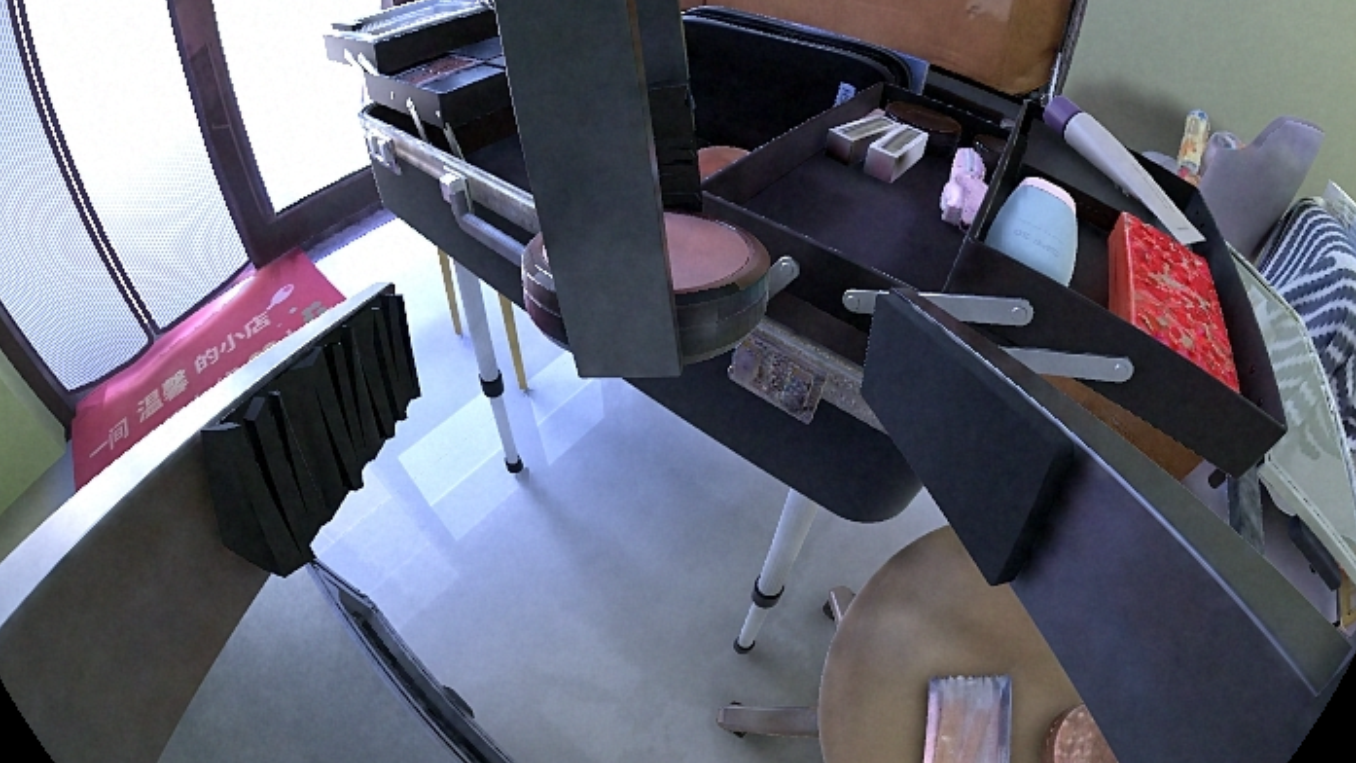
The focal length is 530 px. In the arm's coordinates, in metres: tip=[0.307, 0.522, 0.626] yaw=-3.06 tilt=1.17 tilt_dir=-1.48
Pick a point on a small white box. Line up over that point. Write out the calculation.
Small white box: pixel (884, 160)
Where the gripper would land: (649, 707)
Error right in the image: about 0.141 m
Error up in the image: about 0.217 m
Image right, in the arm's axes = (cos(yaw), sin(yaw)) = (cos(-3.06), sin(-3.06)) = (-0.997, -0.082)
Image up, in the arm's axes = (-sin(yaw), cos(yaw)) = (0.082, -0.997)
Move = error right * image right + error up * image up = 0.141 * (-0.997, -0.082) + 0.217 * (0.082, -0.997) = (-0.123, -0.228) m
New position = tip + move = (0.307, 0.522) + (-0.123, -0.228) = (0.184, 0.294) m
Length of the move = sqrt((-0.123)^2 + (-0.228)^2) = 0.259 m
Lined up to begin with (within 0.02 m)? 0.259 >= 0.02, so no
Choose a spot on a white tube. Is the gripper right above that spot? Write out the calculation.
White tube: pixel (1102, 143)
Where the gripper would land: (649, 707)
Error right in the image: about 0.278 m
Error up in the image: about 0.184 m
Image right, in the arm's axes = (cos(yaw), sin(yaw)) = (cos(-3.06), sin(-3.06)) = (-0.997, -0.082)
Image up, in the arm's axes = (-sin(yaw), cos(yaw)) = (0.082, -0.997)
Move = error right * image right + error up * image up = 0.278 * (-0.997, -0.082) + 0.184 * (0.082, -0.997) = (-0.262, -0.206) m
New position = tip + move = (0.307, 0.522) + (-0.262, -0.206) = (0.045, 0.316) m
Length of the move = sqrt((-0.262)^2 + (-0.206)^2) = 0.333 m
Lined up (within 0.02 m)? 0.333 >= 0.02, so no
